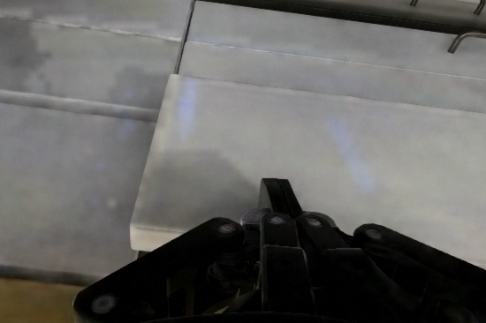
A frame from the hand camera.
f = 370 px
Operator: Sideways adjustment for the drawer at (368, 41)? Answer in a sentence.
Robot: The left/right displacement of the drawer at (368, 41) relative to the tool tip is 17 centimeters to the right.
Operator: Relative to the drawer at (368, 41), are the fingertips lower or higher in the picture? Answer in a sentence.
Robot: The fingertips are lower in the picture.
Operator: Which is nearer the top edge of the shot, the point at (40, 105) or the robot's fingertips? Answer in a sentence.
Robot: The point at (40, 105) is nearer the top of the shot than the robot's fingertips.
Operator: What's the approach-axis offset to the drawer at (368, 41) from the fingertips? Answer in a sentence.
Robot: Moving straight along its axis, the tool tip reaches the level of the drawer at (368, 41) after 33 centimeters.
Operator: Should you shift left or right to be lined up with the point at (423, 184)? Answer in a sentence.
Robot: Relative to my fingers, the point at (423, 184) is on my right.
